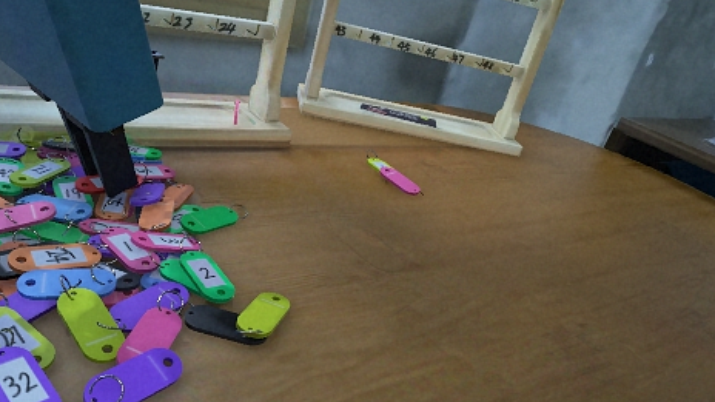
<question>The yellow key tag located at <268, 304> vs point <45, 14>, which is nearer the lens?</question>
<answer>Point <45, 14></answer>
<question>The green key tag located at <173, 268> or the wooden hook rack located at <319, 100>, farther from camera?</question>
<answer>The wooden hook rack</answer>
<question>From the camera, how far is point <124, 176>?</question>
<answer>40.0 cm</answer>
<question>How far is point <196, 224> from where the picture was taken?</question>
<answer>40.3 cm</answer>
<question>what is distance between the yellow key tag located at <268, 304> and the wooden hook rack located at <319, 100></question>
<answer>42.1 cm</answer>
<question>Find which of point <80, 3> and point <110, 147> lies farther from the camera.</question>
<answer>Point <110, 147></answer>
